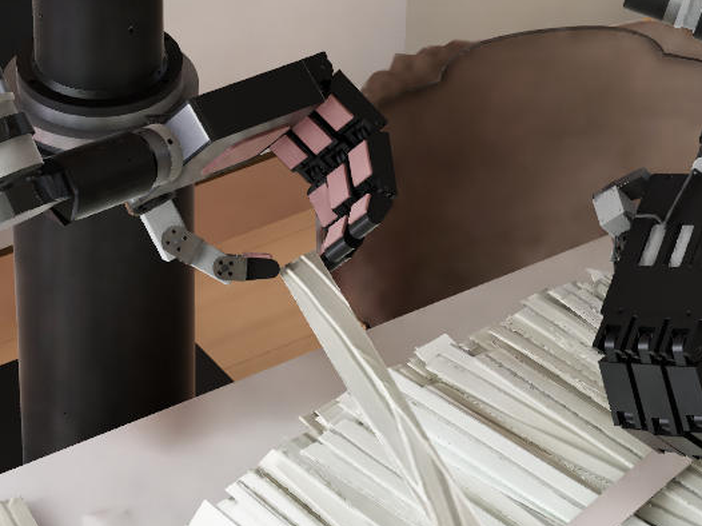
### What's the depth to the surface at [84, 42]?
Somewhere near 9.3 ft.

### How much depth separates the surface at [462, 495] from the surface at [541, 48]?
Roughly 3.3 ft.

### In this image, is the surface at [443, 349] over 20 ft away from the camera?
Nope.

